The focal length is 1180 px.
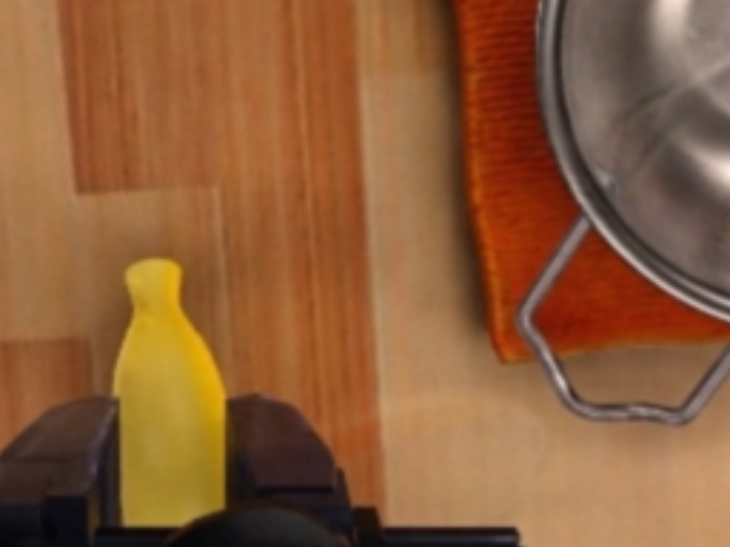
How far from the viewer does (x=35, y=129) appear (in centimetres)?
23.8

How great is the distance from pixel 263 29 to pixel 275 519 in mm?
114

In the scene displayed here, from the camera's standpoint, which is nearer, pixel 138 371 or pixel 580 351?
pixel 138 371

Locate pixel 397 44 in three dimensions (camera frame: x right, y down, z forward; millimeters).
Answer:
(6, -46, 234)

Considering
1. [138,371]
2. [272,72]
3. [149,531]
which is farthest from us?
[272,72]

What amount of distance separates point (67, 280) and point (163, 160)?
0.033 metres

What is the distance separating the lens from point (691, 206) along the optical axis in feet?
0.726

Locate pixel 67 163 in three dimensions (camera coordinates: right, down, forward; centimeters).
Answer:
(-6.2, -2.3, 23.9)

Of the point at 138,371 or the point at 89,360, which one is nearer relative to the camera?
the point at 138,371

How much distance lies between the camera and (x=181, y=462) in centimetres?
20.7

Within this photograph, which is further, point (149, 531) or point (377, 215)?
point (377, 215)

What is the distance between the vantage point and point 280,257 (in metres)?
0.244

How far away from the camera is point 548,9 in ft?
0.634

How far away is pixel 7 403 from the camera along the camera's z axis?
25.1 centimetres

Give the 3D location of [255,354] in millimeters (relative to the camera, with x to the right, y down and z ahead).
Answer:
(-23, 17, 249)

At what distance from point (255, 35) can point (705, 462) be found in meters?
0.126

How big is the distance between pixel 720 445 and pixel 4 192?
156 millimetres

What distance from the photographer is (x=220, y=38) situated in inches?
9.20

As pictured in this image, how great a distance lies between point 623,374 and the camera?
249mm

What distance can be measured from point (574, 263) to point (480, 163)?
1.04 inches

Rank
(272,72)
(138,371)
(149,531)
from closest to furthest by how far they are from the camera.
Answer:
1. (149,531)
2. (138,371)
3. (272,72)

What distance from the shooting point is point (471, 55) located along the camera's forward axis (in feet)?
0.736

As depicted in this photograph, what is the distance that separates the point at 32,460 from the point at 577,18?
0.117m
